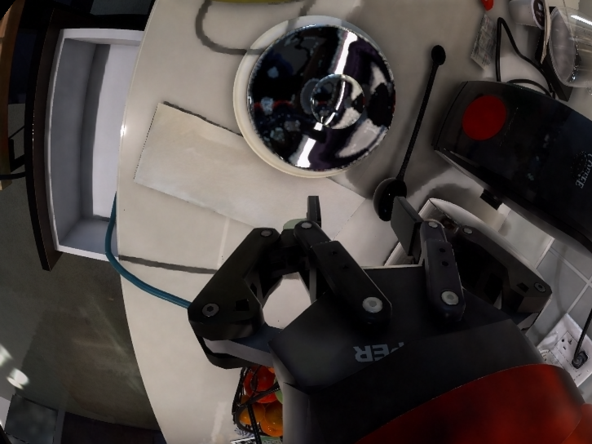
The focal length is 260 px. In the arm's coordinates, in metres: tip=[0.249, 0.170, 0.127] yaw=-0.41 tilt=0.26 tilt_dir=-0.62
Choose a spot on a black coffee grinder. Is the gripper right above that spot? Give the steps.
Black coffee grinder: at (519, 150)
Going straight down, the gripper lands at: (321, 171)
Gap right in the image ≈ 0.144 m
Gap up in the image ≈ 0.046 m
Image right, in the arm's axes = (cos(yaw), sin(yaw)) = (cos(-0.41), sin(-0.41)) = (0.917, -0.399)
Image up, in the arm's axes = (-sin(yaw), cos(yaw)) = (0.399, 0.917)
Move = gap right · image right + gap up · image up = 0.144 · (0.917, -0.399) + 0.046 · (0.399, 0.917) = (0.150, -0.015) m
New position = tip + move = (0.249, 0.170) + (0.150, -0.015) = (0.399, 0.155) m
Length of the move = √(0.150² + (-0.015)²) = 0.151 m
Lined up (within 0.02 m)? 0.151 ≥ 0.02, so no
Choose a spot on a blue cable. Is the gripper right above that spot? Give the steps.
Blue cable: at (146, 289)
Going straight down, the gripper lands at: (321, 171)
Gap right in the image ≈ -0.191 m
Gap up in the image ≈ -0.095 m
Image right, in the arm's axes = (cos(yaw), sin(yaw)) = (cos(-0.41), sin(-0.41)) = (0.917, -0.399)
Image up, in the arm's axes = (-sin(yaw), cos(yaw)) = (0.399, 0.917)
Move = gap right · image right + gap up · image up = -0.191 · (0.917, -0.399) + (-0.095) · (0.399, 0.917) = (-0.213, -0.011) m
New position = tip + move = (0.249, 0.170) + (-0.213, -0.011) = (0.036, 0.159) m
Length of the move = √((-0.213)² + (-0.011)²) = 0.213 m
Lined up (within 0.02 m)? 0.213 ≥ 0.02, so no
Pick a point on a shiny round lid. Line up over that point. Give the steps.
Shiny round lid: at (342, 77)
Going straight down, the gripper lands at: (321, 171)
Gap right in the image ≈ 0.008 m
Gap up in the image ≈ 0.082 m
Image right, in the arm's axes = (cos(yaw), sin(yaw)) = (cos(-0.41), sin(-0.41)) = (0.917, -0.399)
Image up, in the arm's axes = (-sin(yaw), cos(yaw)) = (0.399, 0.917)
Move = gap right · image right + gap up · image up = 0.008 · (0.917, -0.399) + 0.082 · (0.399, 0.917) = (0.040, 0.072) m
New position = tip + move = (0.249, 0.170) + (0.040, 0.072) = (0.289, 0.242) m
Length of the move = √(0.040² + 0.072²) = 0.082 m
Lined up to begin with (within 0.02 m)? 0.082 ≥ 0.02, so no
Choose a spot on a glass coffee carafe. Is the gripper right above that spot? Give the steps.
Glass coffee carafe: at (565, 79)
Going straight down, the gripper lands at: (321, 171)
Gap right in the image ≈ 0.390 m
Gap up in the image ≈ 0.157 m
Image right, in the arm's axes = (cos(yaw), sin(yaw)) = (cos(-0.41), sin(-0.41)) = (0.917, -0.399)
Image up, in the arm's axes = (-sin(yaw), cos(yaw)) = (0.399, 0.917)
Move = gap right · image right + gap up · image up = 0.390 · (0.917, -0.399) + 0.157 · (0.399, 0.917) = (0.420, -0.012) m
New position = tip + move = (0.249, 0.170) + (0.420, -0.012) = (0.669, 0.158) m
Length of the move = √(0.420² + (-0.012)²) = 0.420 m
Lined up (within 0.02 m)? 0.420 ≥ 0.02, so no
